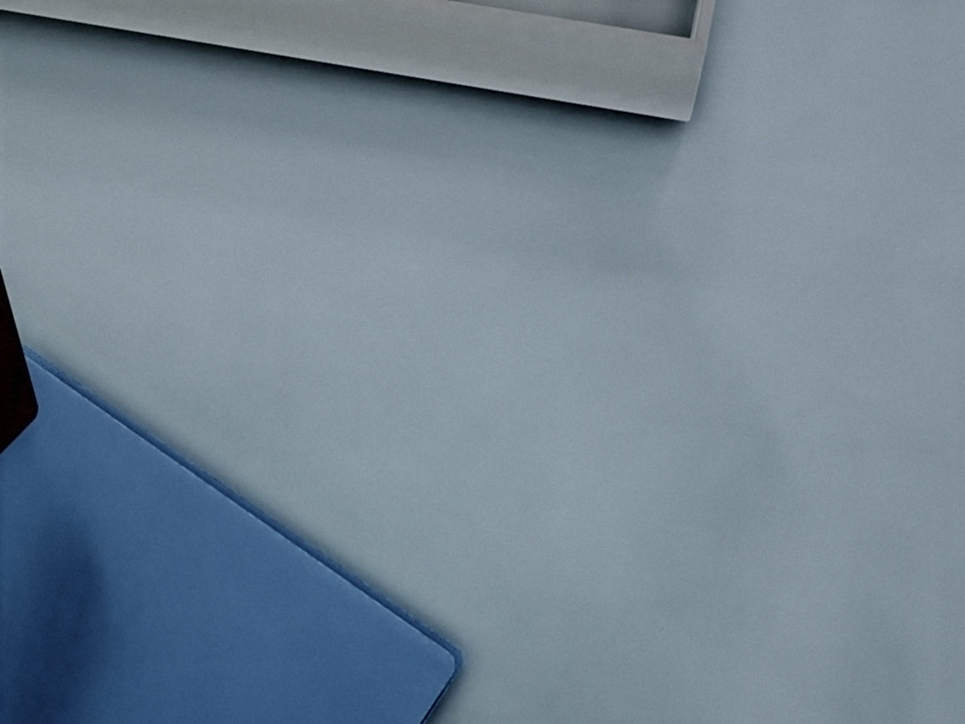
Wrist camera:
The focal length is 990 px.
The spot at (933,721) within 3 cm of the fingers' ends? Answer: No.
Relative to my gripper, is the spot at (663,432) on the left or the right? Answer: right
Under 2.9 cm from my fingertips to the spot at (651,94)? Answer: No.
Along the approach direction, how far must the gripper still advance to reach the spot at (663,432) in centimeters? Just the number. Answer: 4
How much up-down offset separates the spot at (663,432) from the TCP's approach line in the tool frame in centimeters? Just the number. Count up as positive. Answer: -4
